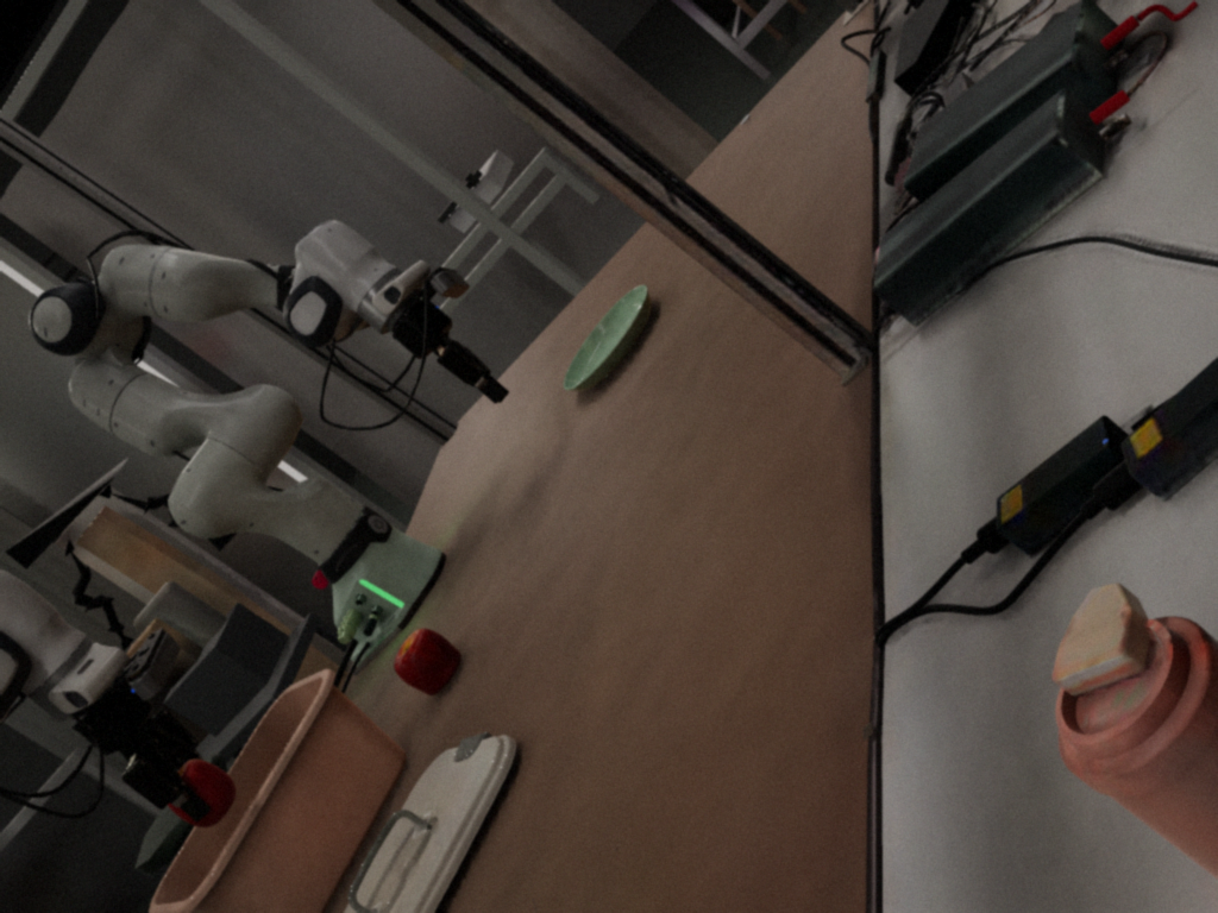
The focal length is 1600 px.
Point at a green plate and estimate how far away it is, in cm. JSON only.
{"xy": [579, 373], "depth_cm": 244.7}
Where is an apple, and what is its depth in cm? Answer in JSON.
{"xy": [431, 655], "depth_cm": 201.2}
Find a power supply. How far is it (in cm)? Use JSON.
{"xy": [912, 271], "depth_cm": 146.3}
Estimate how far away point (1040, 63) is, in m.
1.495
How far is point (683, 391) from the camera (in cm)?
199.0
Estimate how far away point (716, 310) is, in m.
2.094
